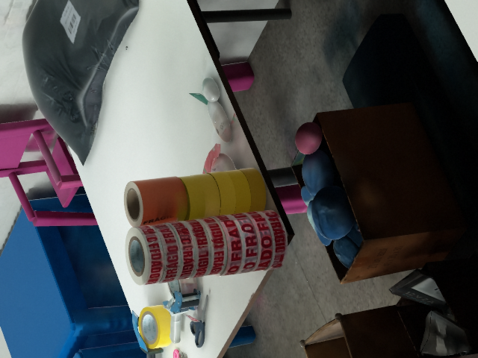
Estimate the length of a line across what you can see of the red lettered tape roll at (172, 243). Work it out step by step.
Actual size ≈ 13.9 cm
Edges: (165, 223), (168, 281)
Apparent size = √((168 − 165)² + (281 − 223)²) = 58 px
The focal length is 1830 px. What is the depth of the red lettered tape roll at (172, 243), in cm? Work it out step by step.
Depth = focal length × actual size ÷ apparent size = 1830 × 13.9 ÷ 58 = 438.6 cm
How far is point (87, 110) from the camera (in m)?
5.406
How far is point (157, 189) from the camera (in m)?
4.441
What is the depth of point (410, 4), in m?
5.276
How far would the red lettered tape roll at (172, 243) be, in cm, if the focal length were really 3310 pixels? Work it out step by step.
Depth = focal length × actual size ÷ apparent size = 3310 × 13.9 ÷ 58 = 793.3 cm
